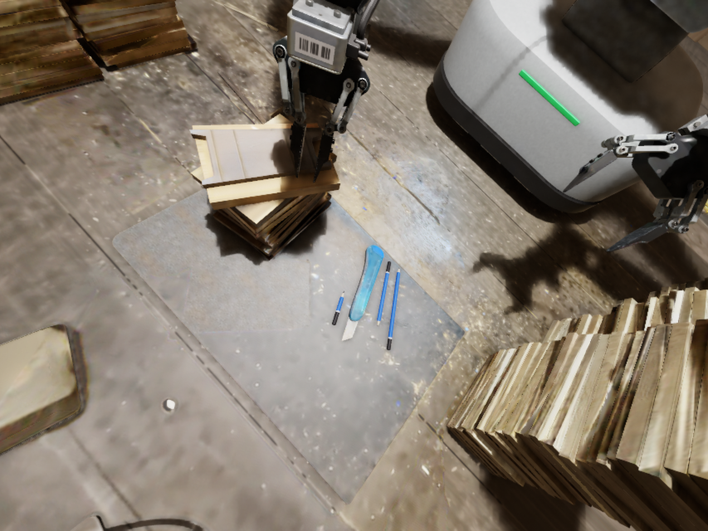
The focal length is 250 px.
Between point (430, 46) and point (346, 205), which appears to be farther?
point (430, 46)

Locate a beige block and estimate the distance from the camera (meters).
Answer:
(3, 411), 0.327 meters

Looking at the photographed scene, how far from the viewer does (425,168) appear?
2.116 ft

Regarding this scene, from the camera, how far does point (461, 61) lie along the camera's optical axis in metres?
0.569

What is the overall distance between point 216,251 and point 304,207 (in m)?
0.171

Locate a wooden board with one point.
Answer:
[225, 192]

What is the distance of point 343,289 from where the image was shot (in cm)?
47.0

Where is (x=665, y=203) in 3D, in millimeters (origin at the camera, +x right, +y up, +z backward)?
(401, 79, -296)

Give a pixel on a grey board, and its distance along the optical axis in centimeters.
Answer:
[194, 272], 42.8 centimeters

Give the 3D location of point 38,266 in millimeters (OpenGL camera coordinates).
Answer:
(-479, -2, -408)

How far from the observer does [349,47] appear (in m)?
0.184

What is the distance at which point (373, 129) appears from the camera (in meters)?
0.650

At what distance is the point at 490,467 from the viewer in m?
0.416

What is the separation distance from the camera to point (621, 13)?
1.419 feet

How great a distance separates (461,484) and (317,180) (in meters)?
0.563

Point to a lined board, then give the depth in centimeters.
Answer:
[275,155], 34.6 centimeters

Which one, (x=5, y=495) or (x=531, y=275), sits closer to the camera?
(x=5, y=495)

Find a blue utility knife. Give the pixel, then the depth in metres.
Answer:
[357, 312], 0.446 metres

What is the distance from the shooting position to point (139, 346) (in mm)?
400

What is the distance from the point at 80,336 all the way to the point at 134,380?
0.338 ft

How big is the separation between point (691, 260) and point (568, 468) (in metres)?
1.050

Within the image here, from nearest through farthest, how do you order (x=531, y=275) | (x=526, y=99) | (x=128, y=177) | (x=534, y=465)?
1. (x=534, y=465)
2. (x=128, y=177)
3. (x=526, y=99)
4. (x=531, y=275)
